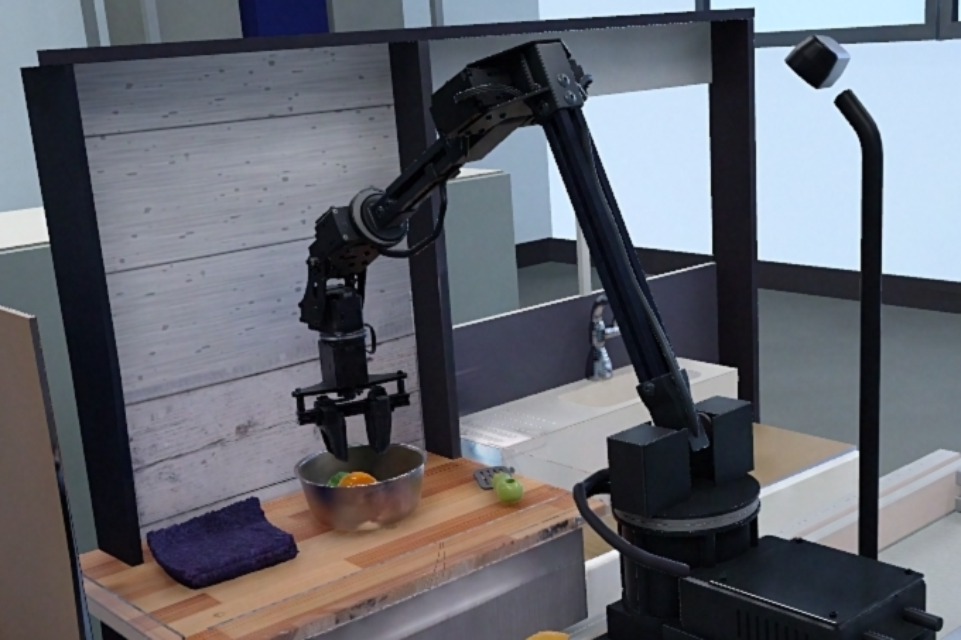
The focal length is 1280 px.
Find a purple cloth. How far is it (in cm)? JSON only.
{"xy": [221, 554], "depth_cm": 100.1}
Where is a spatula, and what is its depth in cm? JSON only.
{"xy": [515, 488], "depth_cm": 110.7}
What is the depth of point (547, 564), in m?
1.097
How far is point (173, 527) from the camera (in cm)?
104.1
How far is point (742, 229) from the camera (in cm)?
149.7
